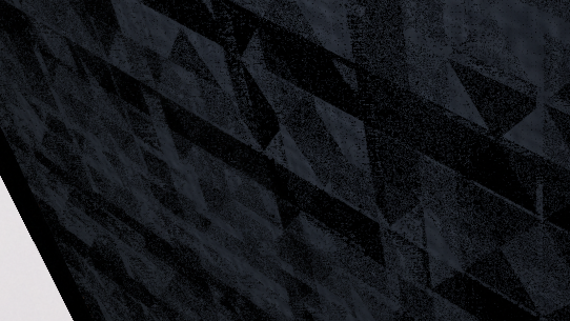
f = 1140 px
**How much is the distance from the spot at (341, 48) to the spot at (158, 124)? Answer in centimeters.**
Measured in 3D, the distance from the spot at (341, 48) to the spot at (158, 124) is 14.8 cm.

**How much is the distance from the spot at (364, 197) to the spot at (133, 304)? Answer in centimeters.**
Measured in 3D, the distance from the spot at (364, 197) to the spot at (133, 304) is 31.4 cm.

**How much is the distance from the spot at (449, 314) to the spot at (351, 187)? Answer in centimeters.**
Measured in 3D, the distance from the spot at (449, 314) to the spot at (351, 187) is 5.3 cm.

